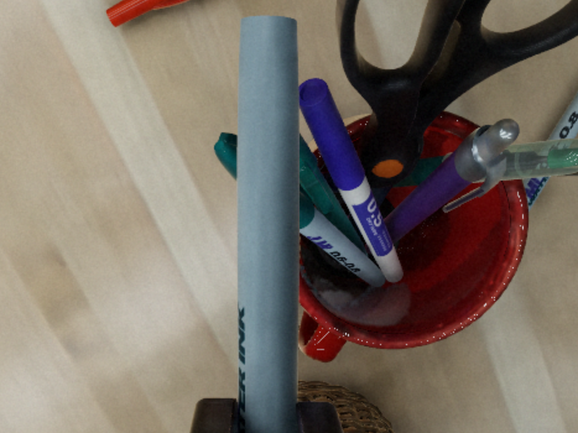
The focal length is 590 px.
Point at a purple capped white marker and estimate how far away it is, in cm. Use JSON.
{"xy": [271, 210], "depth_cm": 9.0}
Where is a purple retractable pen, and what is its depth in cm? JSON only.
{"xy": [426, 199], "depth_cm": 21.1}
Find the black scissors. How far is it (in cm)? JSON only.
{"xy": [395, 149], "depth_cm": 20.0}
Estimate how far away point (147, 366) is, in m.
0.33
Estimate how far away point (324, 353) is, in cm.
24.8
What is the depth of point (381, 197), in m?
0.24
